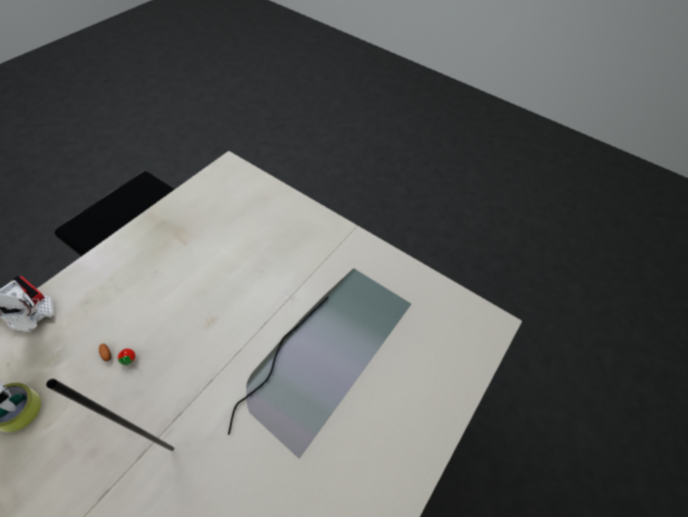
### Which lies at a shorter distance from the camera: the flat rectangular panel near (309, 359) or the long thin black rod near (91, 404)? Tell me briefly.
The long thin black rod.

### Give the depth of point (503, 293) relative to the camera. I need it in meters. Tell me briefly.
That's 2.197 m.

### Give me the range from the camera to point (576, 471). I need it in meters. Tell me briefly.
The depth is 1.727 m.

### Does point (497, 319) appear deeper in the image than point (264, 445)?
yes

